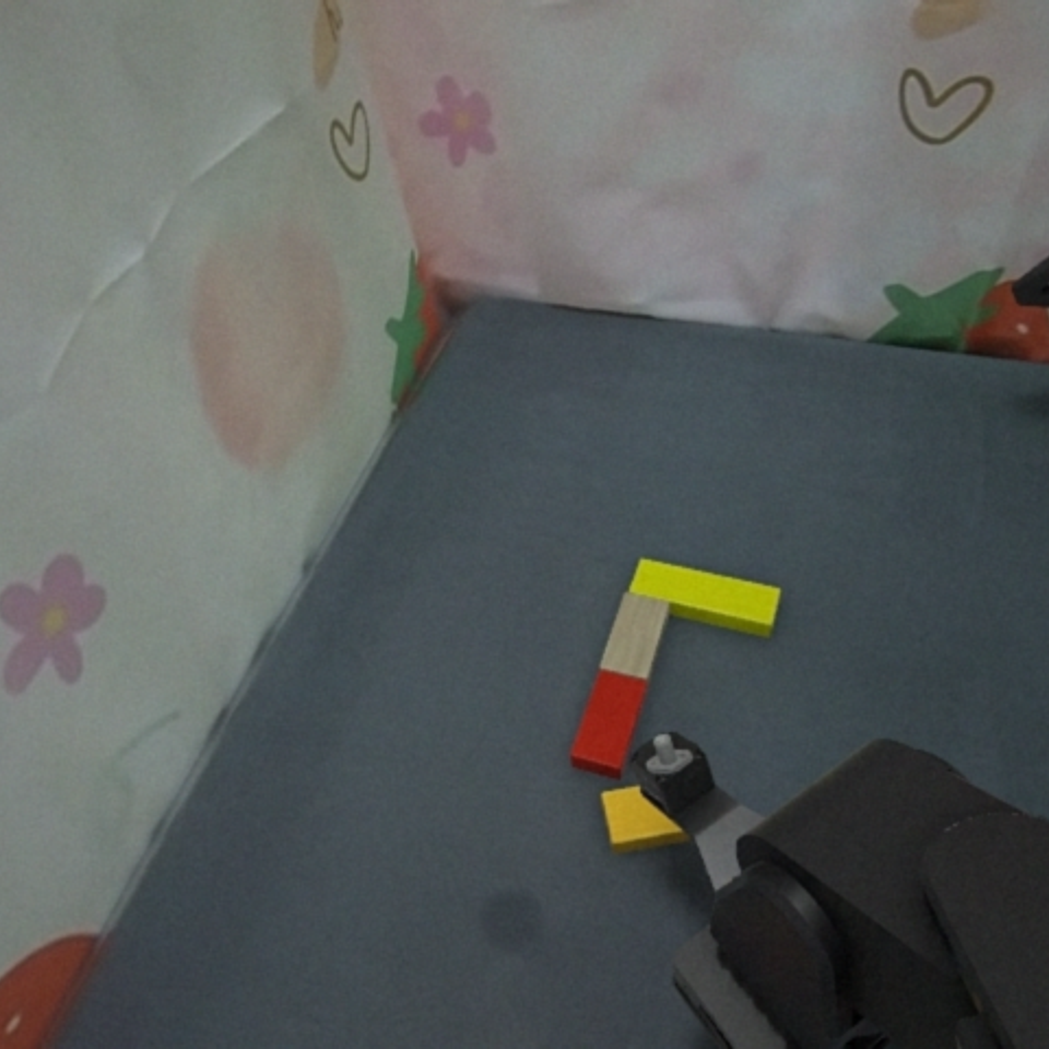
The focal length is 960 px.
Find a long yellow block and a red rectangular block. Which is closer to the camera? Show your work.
Long yellow block: at (746, 602), depth ≈ 61.3 cm
Red rectangular block: at (602, 744), depth ≈ 55.6 cm
Comparison: 55.6 < 61.3
Answer: red rectangular block
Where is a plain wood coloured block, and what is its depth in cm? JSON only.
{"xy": [645, 623], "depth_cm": 60.9}
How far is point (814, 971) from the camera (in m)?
0.287
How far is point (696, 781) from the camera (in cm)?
41.3
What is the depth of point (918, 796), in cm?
28.9
